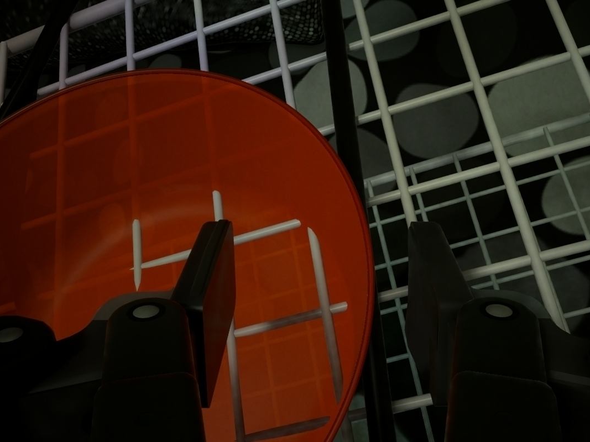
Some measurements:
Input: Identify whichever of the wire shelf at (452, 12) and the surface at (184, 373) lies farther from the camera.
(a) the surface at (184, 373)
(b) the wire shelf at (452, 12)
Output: (b) the wire shelf at (452, 12)
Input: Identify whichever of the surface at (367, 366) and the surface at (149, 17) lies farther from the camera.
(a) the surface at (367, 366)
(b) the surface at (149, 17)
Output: (b) the surface at (149, 17)
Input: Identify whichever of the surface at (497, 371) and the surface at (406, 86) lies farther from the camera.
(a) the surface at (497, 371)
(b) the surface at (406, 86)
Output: (b) the surface at (406, 86)
